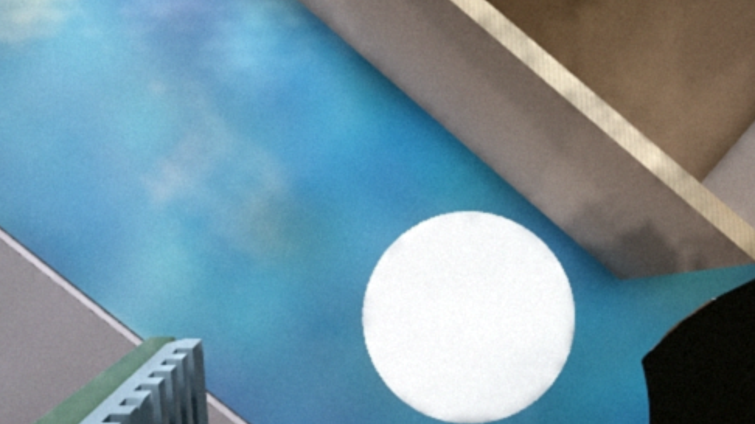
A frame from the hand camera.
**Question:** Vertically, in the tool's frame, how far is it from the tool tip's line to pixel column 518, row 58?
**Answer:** up 5.3 centimetres

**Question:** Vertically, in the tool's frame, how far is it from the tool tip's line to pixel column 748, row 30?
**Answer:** up 7.0 centimetres

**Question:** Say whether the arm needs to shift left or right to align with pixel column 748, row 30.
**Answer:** right

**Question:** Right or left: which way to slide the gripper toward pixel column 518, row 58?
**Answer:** right

